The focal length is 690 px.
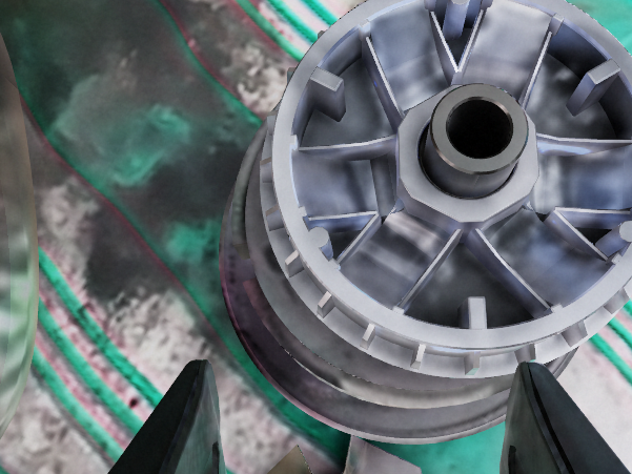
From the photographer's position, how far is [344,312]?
0.625 feet

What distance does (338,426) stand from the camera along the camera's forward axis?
9.92 inches

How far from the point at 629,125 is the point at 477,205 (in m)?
0.052

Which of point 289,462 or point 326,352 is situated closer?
point 326,352

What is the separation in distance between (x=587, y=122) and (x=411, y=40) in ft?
0.188

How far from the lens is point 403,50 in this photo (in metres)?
0.204

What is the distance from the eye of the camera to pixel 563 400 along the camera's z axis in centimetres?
9.6

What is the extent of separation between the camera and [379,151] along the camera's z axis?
20.0cm

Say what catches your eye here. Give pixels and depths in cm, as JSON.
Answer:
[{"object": "dark grey metal sleeve", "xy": [481, 144], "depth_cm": 19.4}]

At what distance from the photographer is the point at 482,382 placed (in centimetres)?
20.9

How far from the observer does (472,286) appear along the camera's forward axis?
0.641 ft

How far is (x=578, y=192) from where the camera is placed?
0.638ft

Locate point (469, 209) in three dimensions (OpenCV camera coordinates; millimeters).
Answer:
(40, -7, 179)

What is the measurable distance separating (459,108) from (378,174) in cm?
3.9

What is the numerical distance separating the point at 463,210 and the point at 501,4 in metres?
0.063

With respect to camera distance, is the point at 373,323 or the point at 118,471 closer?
the point at 118,471

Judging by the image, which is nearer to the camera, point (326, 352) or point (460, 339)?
point (460, 339)

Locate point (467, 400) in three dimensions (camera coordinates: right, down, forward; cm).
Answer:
(4.6, 5.0, 20.8)
